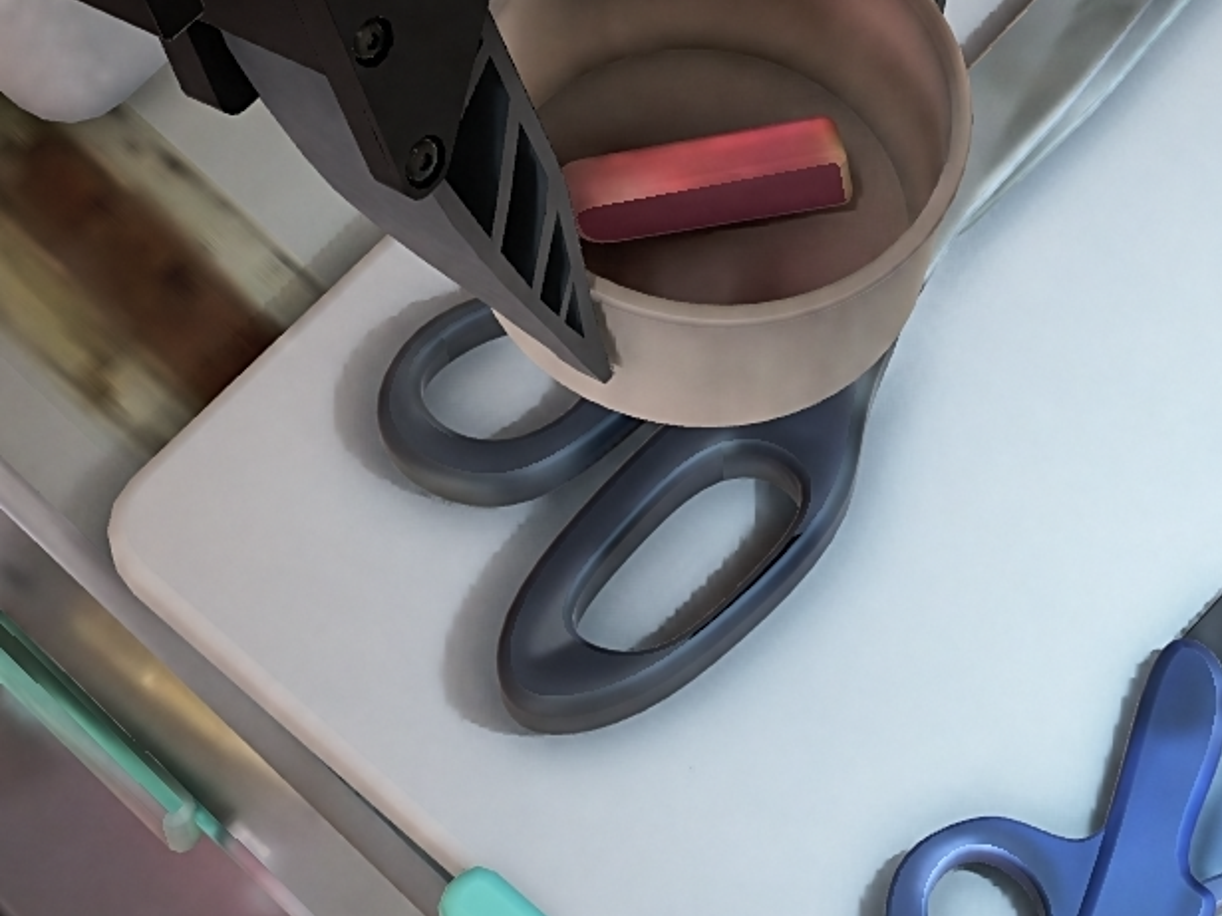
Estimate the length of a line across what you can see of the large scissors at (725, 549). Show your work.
Actual size: about 3.7 cm
Edges: (631, 455), (779, 603)
Apparent size = sqrt((779 - 631)^2 + (603 - 455)^2) = 209 px
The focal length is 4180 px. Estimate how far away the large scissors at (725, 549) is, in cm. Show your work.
Depth = focal length * actual size / apparent size = 4180 * 3.7 / 209 = 74.0 cm
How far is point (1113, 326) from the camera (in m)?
0.766
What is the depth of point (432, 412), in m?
0.756
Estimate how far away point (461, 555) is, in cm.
74.3
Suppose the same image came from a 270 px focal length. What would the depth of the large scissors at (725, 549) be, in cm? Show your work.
Depth = focal length * actual size / apparent size = 270 * 3.7 / 209 = 4.8 cm
